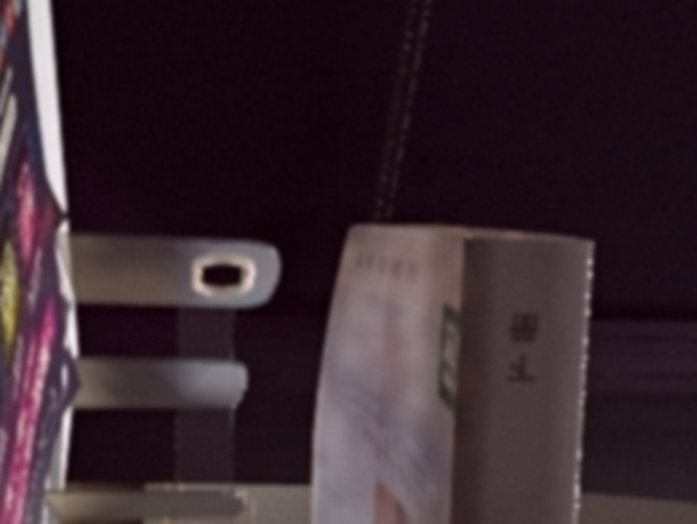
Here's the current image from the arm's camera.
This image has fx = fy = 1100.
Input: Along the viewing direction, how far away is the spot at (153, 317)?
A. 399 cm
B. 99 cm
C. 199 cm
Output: C
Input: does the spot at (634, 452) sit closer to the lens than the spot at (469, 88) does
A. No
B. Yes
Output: A
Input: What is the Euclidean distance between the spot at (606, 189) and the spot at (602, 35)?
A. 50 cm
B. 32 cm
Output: B
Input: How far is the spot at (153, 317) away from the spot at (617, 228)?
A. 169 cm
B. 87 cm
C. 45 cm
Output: B
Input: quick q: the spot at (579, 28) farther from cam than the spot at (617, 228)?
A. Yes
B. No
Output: B
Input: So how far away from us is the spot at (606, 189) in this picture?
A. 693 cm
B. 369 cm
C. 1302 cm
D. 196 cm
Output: D
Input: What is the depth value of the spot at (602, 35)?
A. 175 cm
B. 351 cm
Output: A
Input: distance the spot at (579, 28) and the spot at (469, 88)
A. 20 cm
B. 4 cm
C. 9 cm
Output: A
